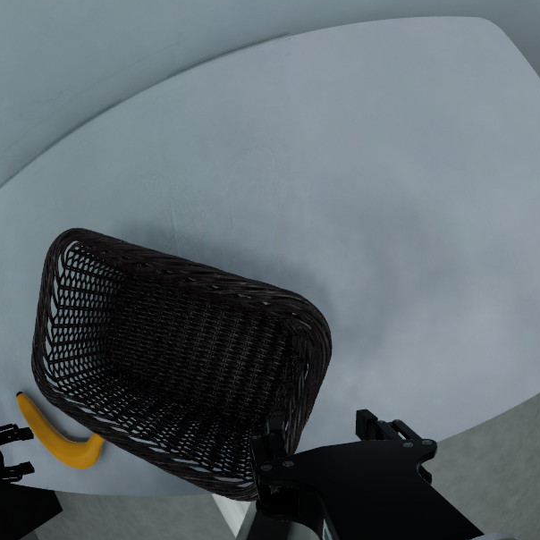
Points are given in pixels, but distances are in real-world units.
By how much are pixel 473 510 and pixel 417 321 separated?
1.300 metres

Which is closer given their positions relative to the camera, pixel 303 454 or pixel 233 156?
pixel 303 454

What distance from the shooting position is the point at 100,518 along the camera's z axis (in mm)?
1067

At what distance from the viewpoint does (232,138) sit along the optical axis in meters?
0.374

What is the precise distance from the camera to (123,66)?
0.357 meters

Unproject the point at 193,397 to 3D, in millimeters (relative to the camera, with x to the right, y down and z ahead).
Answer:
(-89, 149, 336)

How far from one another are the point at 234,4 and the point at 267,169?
0.814 ft

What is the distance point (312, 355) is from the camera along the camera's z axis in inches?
8.91

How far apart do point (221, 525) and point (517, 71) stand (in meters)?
1.672

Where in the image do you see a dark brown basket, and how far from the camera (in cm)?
(197, 332), 33.9 cm

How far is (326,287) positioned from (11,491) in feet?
5.848

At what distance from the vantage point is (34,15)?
20.5 centimetres

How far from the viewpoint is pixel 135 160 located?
394 millimetres

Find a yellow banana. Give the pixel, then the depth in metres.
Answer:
[58, 446], 0.325 metres

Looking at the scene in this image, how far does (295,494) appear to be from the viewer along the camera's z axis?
0.392 ft

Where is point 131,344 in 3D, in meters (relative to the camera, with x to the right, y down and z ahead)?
(-0.170, 0.091, 0.350)

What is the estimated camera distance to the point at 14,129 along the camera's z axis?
35.6 centimetres

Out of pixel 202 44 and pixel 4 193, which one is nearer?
pixel 202 44

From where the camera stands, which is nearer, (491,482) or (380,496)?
(380,496)
